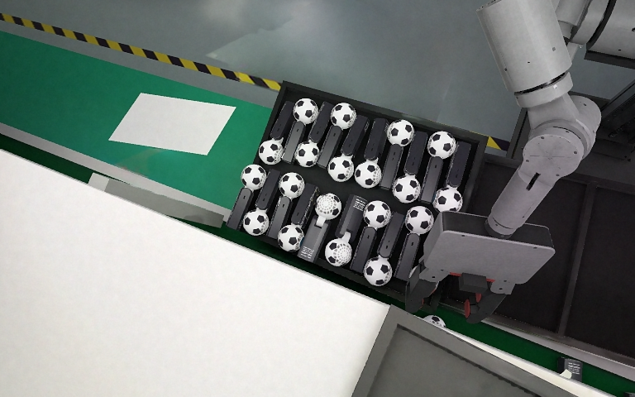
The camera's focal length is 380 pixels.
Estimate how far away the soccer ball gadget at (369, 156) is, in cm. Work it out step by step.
Actual size ≈ 17.8 cm
Edge pixels: (365, 187), (376, 118)
Size in pixels = sqrt((376 - 365)^2 + (187 - 118)^2) = 70 px
Distance from the camera = focal length * actual size / size in pixels = 380 * 17.8 / 70 = 96.6 cm
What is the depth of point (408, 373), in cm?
53.4
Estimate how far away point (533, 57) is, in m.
0.432
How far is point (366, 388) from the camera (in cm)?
52.6
